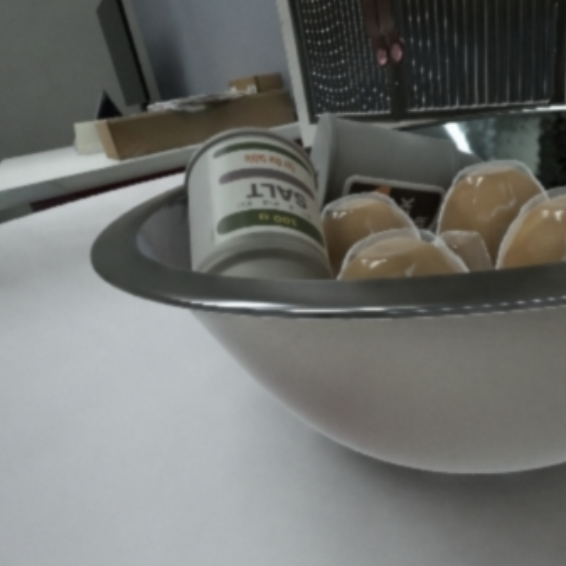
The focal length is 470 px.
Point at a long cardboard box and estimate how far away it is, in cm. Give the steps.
Position in the image: (199, 117)
Opposite edges: (101, 142), (292, 107)
Size in pixels = sqrt((292 - 101)**2 + (142 - 107)**2) = 194 px
Real size ~ 46.2 cm
Depth = focal length * real size / size in pixels = 470 * 46.2 / 194 = 111.9 cm
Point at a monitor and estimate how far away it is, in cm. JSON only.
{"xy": [128, 61], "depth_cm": 185.7}
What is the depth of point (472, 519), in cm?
11.3
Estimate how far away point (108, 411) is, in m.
0.180
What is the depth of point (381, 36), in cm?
46.6
